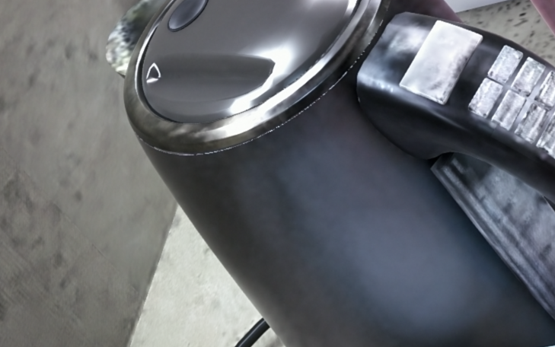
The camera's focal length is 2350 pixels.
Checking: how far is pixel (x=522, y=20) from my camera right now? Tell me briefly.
Its depth is about 121.5 cm.

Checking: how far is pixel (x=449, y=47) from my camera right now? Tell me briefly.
Its depth is about 86.1 cm.

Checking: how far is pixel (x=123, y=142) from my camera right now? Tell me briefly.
Its depth is about 123.6 cm.

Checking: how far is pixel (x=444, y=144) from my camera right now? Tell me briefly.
Its depth is about 86.2 cm.

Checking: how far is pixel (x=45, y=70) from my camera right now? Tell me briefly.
Its depth is about 119.0 cm.

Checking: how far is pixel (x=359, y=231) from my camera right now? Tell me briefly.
Its depth is about 89.8 cm.

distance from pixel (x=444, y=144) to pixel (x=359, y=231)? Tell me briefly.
About 5.7 cm.

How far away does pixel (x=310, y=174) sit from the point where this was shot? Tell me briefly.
That's 88.1 cm.

